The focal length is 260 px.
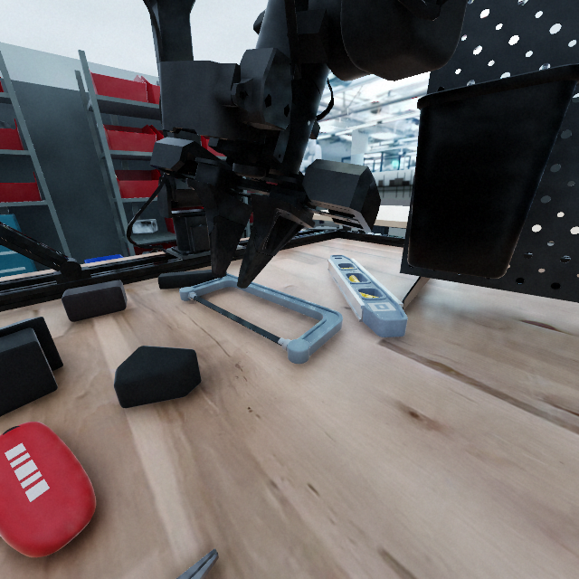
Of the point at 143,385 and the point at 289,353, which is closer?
the point at 143,385

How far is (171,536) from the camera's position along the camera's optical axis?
0.101 meters

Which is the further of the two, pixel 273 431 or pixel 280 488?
pixel 273 431

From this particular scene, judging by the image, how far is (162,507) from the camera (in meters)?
0.111

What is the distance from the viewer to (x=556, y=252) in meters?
0.235

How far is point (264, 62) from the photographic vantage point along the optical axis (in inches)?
4.73

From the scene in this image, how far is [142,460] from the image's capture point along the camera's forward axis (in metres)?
0.130

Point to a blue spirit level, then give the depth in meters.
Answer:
(387,317), 0.229 meters

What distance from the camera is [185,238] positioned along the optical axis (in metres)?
0.433

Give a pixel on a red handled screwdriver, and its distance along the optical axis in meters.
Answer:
(28, 455), 0.118 meters

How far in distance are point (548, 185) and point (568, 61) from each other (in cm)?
9.2

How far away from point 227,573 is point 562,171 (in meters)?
0.349

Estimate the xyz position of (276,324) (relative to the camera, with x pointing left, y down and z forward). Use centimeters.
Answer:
(1.3, 3.5, 25.7)

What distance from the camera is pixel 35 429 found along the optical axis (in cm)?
13.3

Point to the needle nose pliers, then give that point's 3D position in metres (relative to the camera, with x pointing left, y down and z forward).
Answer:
[205, 564], at (0.028, 0.093, 0.087)

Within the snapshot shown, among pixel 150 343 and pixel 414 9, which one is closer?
pixel 414 9

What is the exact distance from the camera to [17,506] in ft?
0.329

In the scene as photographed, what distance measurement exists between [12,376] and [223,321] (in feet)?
0.491

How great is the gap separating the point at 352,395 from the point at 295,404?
3.8 cm

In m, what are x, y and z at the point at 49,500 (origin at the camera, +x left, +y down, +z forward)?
(0.094, 0.083, 0.101)
